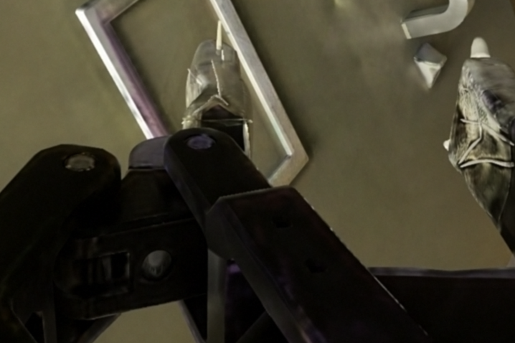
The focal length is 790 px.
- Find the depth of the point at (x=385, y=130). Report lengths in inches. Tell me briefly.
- 12.1 in from the camera.
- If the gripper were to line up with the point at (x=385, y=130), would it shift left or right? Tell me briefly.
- Right, no doubt.
